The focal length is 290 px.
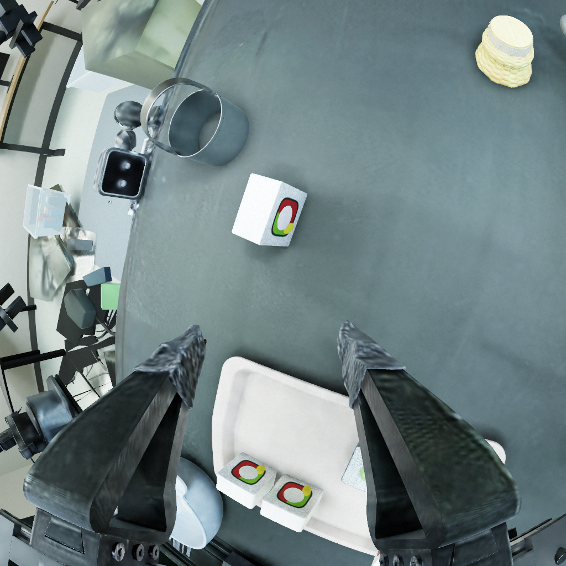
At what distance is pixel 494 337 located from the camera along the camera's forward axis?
0.449 feet

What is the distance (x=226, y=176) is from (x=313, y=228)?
0.277 ft

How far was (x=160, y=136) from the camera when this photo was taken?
0.250 meters

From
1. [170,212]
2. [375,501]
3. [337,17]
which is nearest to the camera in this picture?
[375,501]

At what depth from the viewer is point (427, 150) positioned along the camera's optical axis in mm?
146

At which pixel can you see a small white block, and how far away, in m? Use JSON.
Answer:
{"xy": [255, 222], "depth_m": 0.162}

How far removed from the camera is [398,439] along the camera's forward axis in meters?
0.056

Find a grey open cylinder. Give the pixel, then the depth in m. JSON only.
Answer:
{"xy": [193, 120], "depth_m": 0.211}

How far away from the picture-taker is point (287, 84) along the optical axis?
7.23 inches

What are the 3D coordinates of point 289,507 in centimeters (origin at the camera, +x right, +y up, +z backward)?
(0.5, -16.6, -17.2)

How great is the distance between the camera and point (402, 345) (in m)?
0.164

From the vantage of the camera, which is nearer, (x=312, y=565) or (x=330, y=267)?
(x=330, y=267)

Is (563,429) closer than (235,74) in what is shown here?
Yes

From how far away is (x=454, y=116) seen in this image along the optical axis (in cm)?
13.5

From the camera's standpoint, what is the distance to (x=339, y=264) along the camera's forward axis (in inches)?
7.07

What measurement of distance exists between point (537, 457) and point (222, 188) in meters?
0.308

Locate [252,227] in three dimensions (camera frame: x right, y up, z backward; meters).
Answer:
(-0.017, 0.031, -0.163)

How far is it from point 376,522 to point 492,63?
22.9cm

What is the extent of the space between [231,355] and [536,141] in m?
0.263
